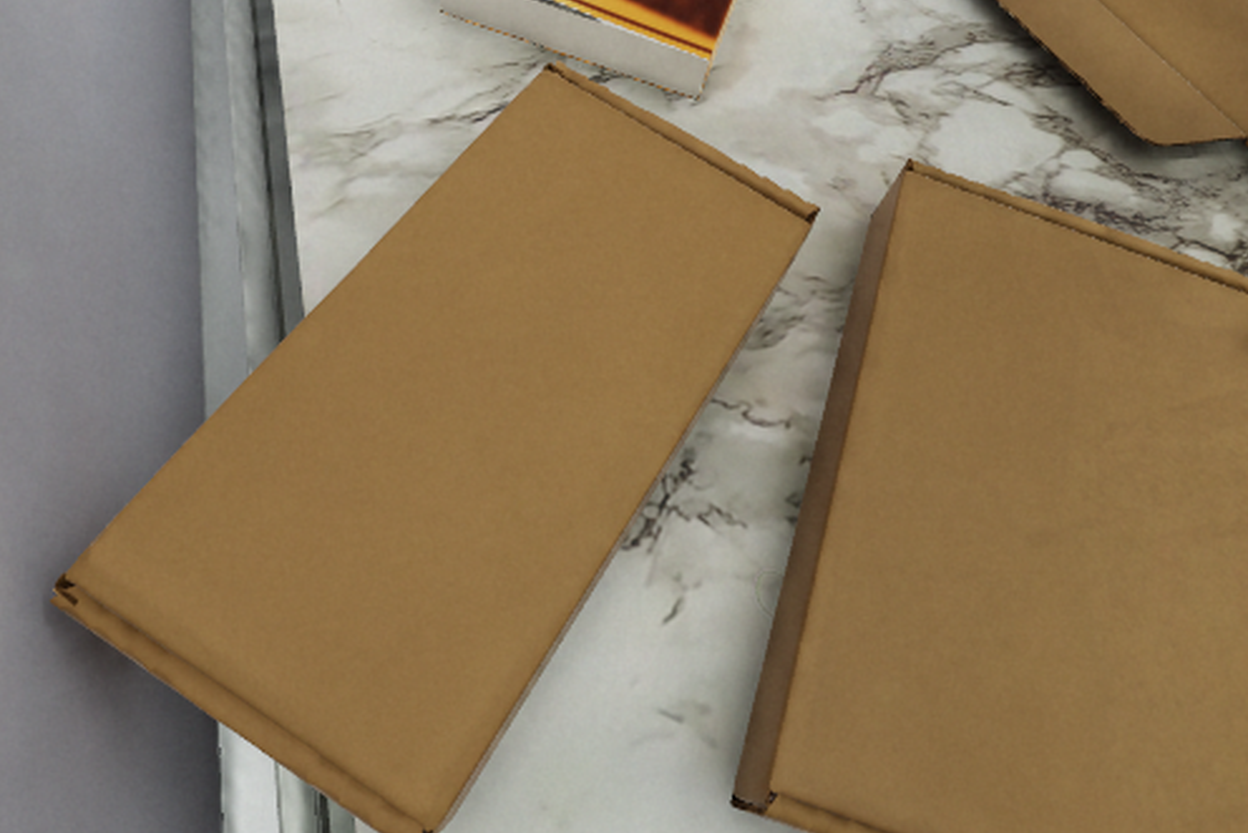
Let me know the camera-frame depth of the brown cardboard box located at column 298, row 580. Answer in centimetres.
16.4 centimetres
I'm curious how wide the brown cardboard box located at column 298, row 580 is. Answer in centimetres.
9.2 centimetres
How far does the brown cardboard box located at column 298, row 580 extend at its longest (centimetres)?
18.4 centimetres
